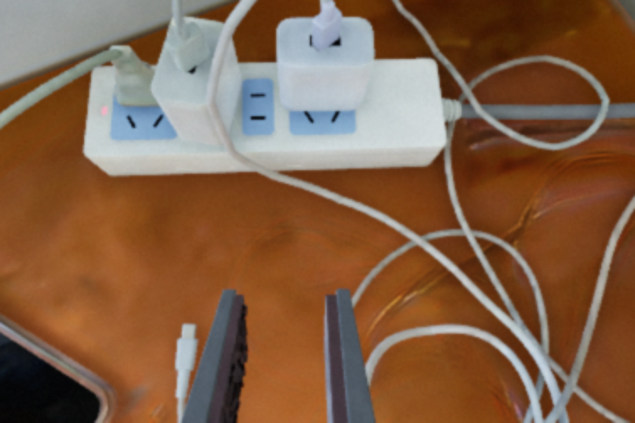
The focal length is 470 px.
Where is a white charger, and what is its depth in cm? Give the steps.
Position in the image: (312, 81)
Opposite edges: (278, 64), (372, 64)
Apparent span = 372 − 278 = 94 px
Physical span ≈ 4.0 cm
Distance = focal length × physical span / apparent span = 470 × 4.0 / 94 = 20.0 cm
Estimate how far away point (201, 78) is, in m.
0.195
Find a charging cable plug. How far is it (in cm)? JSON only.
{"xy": [186, 339], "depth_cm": 23.4}
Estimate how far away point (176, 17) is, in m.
0.169
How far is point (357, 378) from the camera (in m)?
0.100
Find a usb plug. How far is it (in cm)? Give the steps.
Position in the image: (197, 51)
Opposite edges: (169, 50), (203, 34)
Apparent span = √((203 − 169)² + (50 − 34)²) = 38 px
Physical span ≈ 1.4 cm
Distance = focal length × physical span / apparent span = 470 × 1.4 / 38 = 17.3 cm
